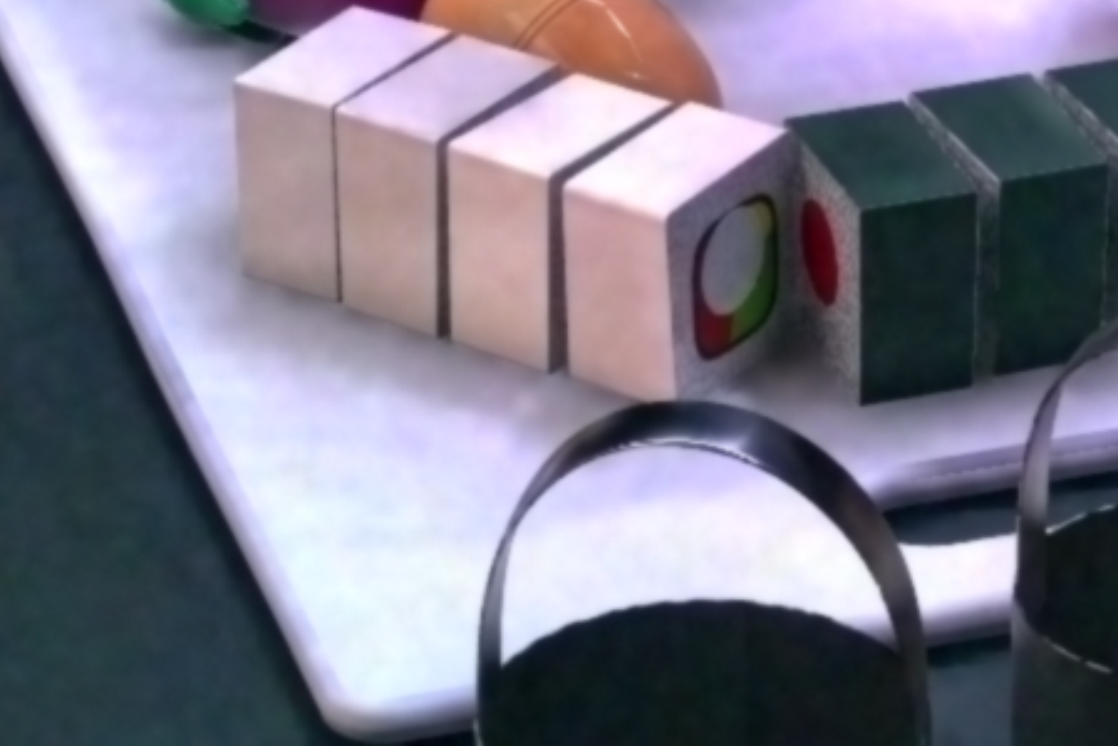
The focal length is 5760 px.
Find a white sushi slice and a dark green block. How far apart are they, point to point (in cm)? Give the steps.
White sushi slice: pixel (392, 192), depth ≈ 95.6 cm
Dark green block: pixel (913, 283), depth ≈ 93.2 cm
Gap in the image plane ≈ 8.7 cm
Depth gap = 95.6 - 93.2 = 2.4 cm
Total distance = √(gap in the image plane² + depth gap²) = √(8.7² + 2.4²) = 9.0 cm
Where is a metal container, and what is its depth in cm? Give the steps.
Pixel: (705, 687)
Edges: (488, 572), (909, 572)
Span in the image = 909 - 488 = 421 px
Real span ≈ 6.0 cm
Distance from the camera = focal length × real span / span in the image = 5760 × 6.0 / 421 = 82.1 cm
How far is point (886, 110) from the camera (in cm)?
95.7
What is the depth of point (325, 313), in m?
0.970
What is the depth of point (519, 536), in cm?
90.0
